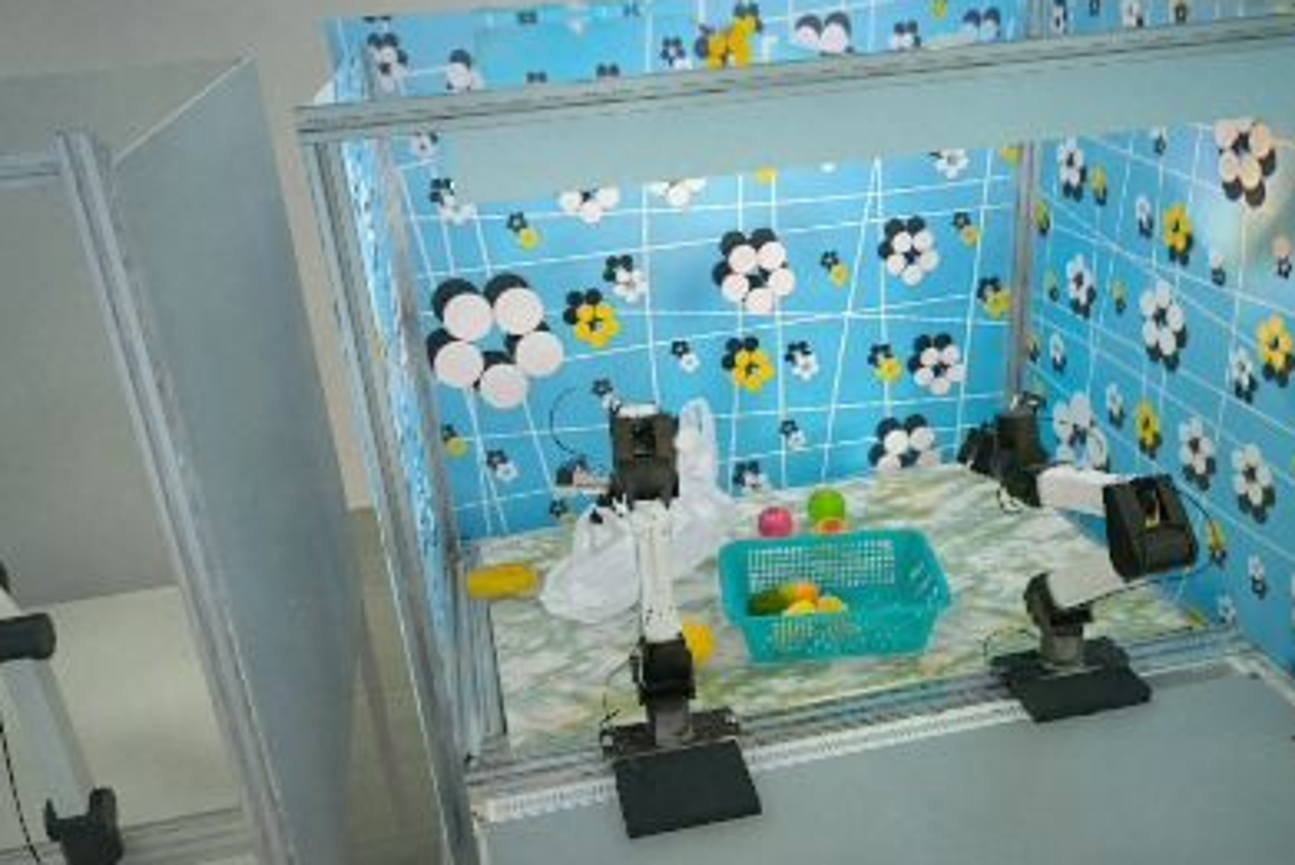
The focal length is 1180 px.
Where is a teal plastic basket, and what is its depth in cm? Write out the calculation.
Pixel: (733, 568)
Edge pixels: (722, 604), (950, 586)
Apparent size = √((950 - 722)² + (604 - 586)²) = 229 px
True size ≈ 36.0 cm
Depth = focal length · true size / apparent size = 1180 · 36.0 / 229 = 185.5 cm
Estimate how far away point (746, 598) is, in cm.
206.1
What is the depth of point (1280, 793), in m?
1.547
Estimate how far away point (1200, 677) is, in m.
1.782
